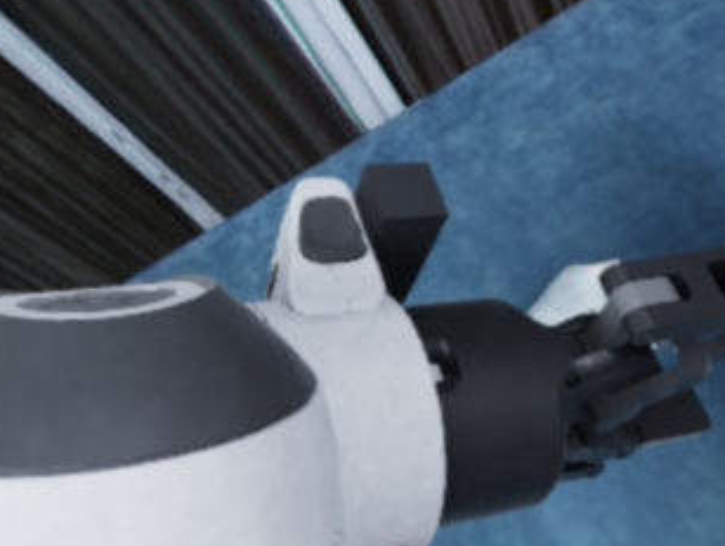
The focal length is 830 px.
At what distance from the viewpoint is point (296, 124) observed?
92.7cm

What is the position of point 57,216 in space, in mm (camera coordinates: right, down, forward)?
(-396, -76, 1072)

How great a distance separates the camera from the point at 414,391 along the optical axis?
25.1cm

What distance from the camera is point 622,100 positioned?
2.281 ft

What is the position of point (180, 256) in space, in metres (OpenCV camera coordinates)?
(-0.184, -0.019, 0.836)

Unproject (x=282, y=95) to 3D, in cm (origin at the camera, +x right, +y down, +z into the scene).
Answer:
(-8.7, -19.2, 87.7)

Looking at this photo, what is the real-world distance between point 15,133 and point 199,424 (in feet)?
3.29

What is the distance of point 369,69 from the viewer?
0.81m

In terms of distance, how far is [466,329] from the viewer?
27.8 centimetres

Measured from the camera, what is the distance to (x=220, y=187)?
1.24 m

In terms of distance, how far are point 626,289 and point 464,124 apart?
1.687 ft

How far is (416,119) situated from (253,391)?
2.164 feet

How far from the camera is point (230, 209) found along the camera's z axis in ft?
4.32

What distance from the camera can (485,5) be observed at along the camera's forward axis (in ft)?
2.76

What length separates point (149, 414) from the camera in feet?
0.45
